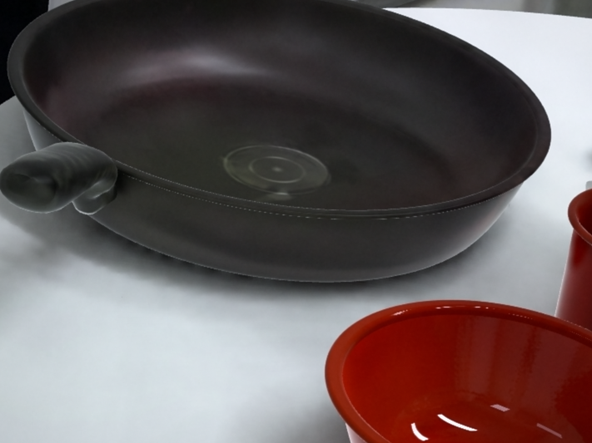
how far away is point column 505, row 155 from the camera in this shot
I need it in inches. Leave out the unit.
51.1

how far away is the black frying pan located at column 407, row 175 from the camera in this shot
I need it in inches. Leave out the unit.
51.5

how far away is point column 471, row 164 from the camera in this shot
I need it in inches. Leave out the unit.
52.0

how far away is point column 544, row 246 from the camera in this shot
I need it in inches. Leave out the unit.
49.8

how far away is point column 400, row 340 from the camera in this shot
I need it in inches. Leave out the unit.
41.1

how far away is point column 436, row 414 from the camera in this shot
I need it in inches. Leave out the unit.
41.6

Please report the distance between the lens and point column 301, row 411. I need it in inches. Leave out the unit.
42.0

